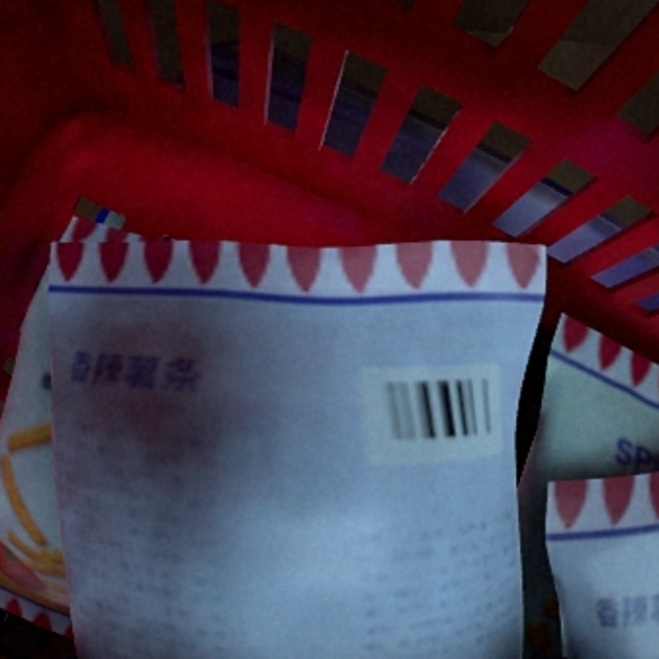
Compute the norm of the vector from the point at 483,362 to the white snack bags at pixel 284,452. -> 40 mm
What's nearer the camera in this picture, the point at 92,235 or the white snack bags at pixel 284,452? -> The white snack bags at pixel 284,452
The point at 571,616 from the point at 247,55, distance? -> 122 mm
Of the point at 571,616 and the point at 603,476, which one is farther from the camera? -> The point at 603,476
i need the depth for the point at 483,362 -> 101 mm
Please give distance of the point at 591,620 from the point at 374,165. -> 101 mm
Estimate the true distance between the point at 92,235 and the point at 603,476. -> 132 mm
